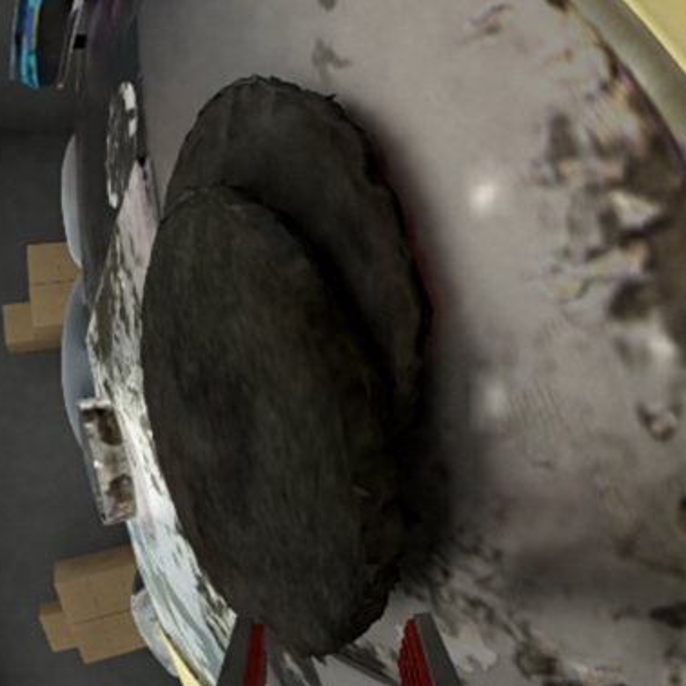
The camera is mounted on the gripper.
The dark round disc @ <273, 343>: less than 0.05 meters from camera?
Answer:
no
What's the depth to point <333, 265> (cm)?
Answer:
I'd estimate 12.7 centimeters.
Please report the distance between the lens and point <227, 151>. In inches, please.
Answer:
6.6 inches or so.
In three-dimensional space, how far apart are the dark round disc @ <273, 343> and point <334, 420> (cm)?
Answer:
Straight line: 3.1 centimeters.
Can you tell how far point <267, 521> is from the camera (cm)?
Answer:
Maybe 14.2 centimeters.
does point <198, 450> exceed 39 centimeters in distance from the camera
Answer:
no
